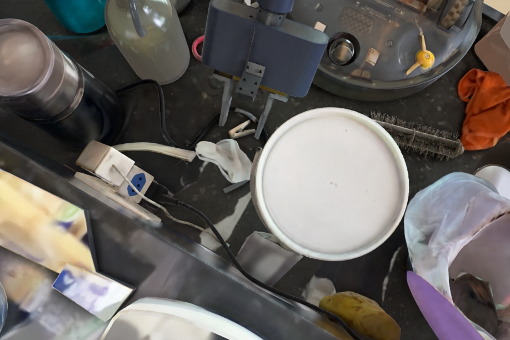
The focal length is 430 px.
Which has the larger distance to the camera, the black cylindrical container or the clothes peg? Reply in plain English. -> I think the clothes peg.
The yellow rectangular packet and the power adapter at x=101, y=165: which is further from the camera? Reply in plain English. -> The power adapter lies farther out.
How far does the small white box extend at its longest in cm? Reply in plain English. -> Somewhere around 6.8 centimetres.
